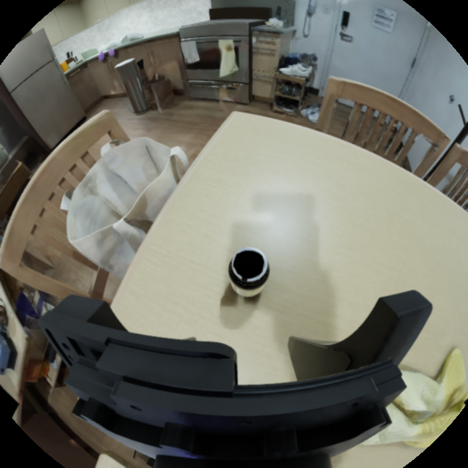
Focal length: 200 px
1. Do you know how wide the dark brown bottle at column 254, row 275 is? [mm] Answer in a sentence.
Measured across, the dark brown bottle at column 254, row 275 comes to 45 millimeters.
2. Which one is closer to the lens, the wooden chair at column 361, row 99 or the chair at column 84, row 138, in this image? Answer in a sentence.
Between the wooden chair at column 361, row 99 and the chair at column 84, row 138, the one that comes first in depth is the chair.
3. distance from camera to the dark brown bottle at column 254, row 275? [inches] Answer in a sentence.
Measured from the camera, the dark brown bottle at column 254, row 275 is 10.9 inches away.
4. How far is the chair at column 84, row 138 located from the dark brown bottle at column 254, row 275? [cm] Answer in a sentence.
Between the chair at column 84, row 138 and the dark brown bottle at column 254, row 275, the distance is 50.2 centimeters.
